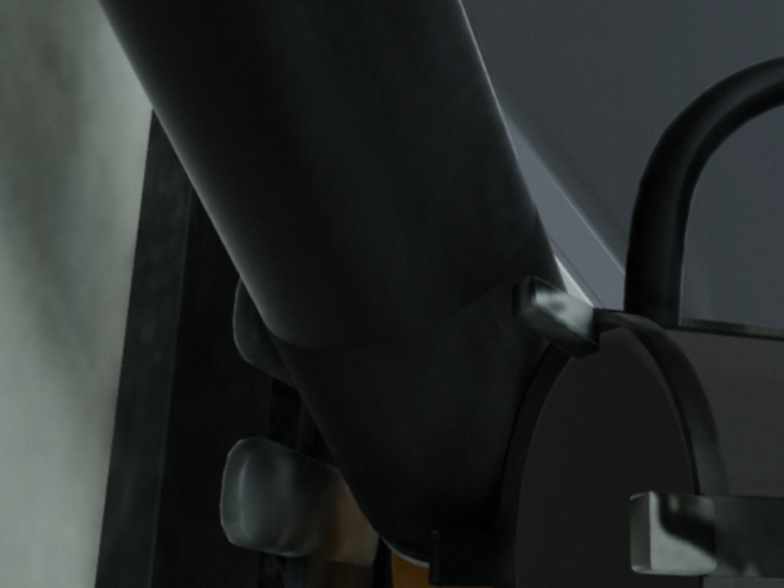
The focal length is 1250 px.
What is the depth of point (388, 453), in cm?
29.9
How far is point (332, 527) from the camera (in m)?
0.349
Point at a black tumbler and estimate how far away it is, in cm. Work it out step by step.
Location: (421, 378)
Opposite edges: (221, 239), (496, 97)
Apparent span = sqrt((496 - 221)^2 + (239 - 97)^2) = 309 px
Physical span ≈ 7.0 cm
Distance = focal length * physical span / apparent span = 1250 * 7.0 / 309 = 28.3 cm
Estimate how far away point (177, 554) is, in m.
0.380
